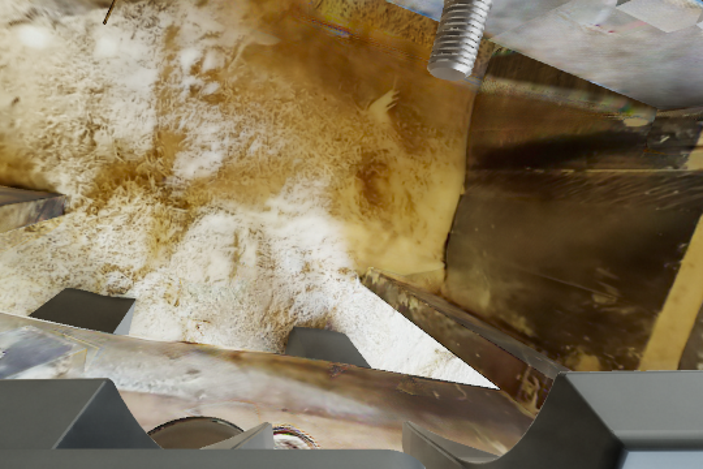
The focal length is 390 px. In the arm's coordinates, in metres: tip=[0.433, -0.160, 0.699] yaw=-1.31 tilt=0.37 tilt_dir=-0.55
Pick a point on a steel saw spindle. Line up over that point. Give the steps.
Steel saw spindle: pixel (451, 35)
Going straight down, the gripper lands at: (242, 219)
Gap right in the picture ≈ 0.086 m
Gap up in the picture ≈ 0.163 m
Picture right, in the arm's axes = (cos(yaw), sin(yaw)) = (cos(-1.31), sin(-1.31)) = (0.258, -0.966)
Picture up, in the arm's axes = (-sin(yaw), cos(yaw)) = (0.966, 0.258)
Move = gap right · picture right + gap up · picture up = 0.086 · (0.258, -0.966) + 0.163 · (0.966, 0.258) = (0.180, -0.041) m
New position = tip + move = (0.433, -0.160) + (0.180, -0.041) = (0.613, -0.201) m
Length of the move = √(0.180² + (-0.041)²) = 0.185 m
Lined up to begin with (within 0.02 m)? 0.185 ≥ 0.02, so no
